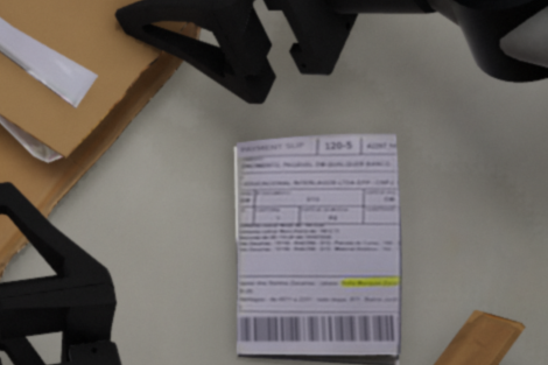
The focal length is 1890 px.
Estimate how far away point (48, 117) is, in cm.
89.1
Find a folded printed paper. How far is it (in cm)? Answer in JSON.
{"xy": [307, 215], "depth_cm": 91.4}
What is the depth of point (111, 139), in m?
0.93
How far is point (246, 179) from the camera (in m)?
0.93
